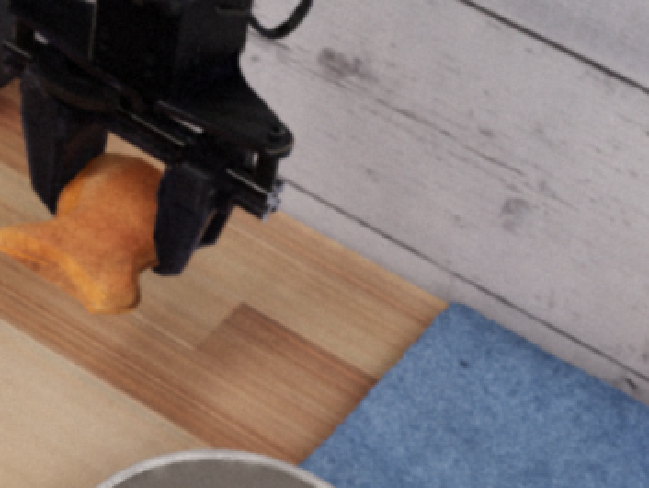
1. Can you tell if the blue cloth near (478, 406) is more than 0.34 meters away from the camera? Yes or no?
yes
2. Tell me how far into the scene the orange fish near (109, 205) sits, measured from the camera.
The distance between the lens and the orange fish near (109, 205) is 0.523 meters.
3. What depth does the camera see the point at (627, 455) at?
In this image, the depth of the point at (627, 455) is roughly 0.565 meters.
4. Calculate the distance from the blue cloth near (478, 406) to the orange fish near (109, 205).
As the crow flies, the blue cloth near (478, 406) to the orange fish near (109, 205) is 0.144 meters.
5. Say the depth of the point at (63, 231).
The estimated depth of the point at (63, 231) from the camera is 0.510 meters.
